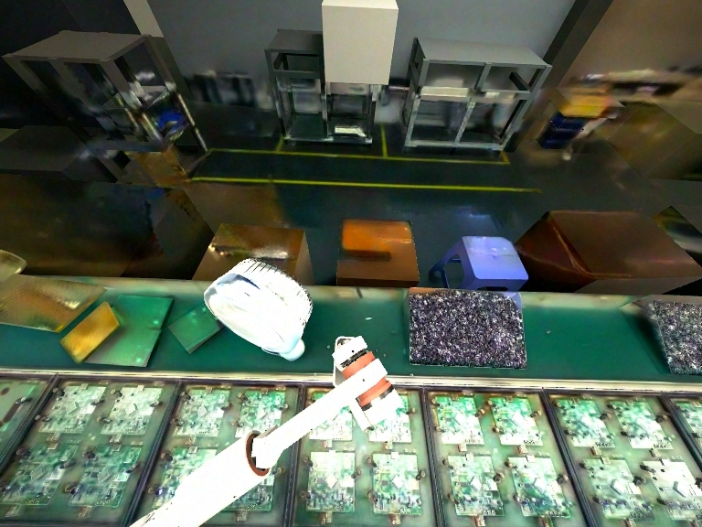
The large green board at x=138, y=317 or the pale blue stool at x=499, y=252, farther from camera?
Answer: The pale blue stool.
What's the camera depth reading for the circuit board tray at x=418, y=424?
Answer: About 57.3 cm.
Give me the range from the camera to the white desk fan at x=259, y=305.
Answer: About 46.1 cm.
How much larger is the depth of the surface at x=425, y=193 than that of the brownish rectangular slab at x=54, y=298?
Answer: About 148.1 cm.
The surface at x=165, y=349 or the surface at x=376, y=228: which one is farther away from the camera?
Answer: The surface at x=376, y=228.
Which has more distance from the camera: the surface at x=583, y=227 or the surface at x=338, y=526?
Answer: The surface at x=583, y=227.
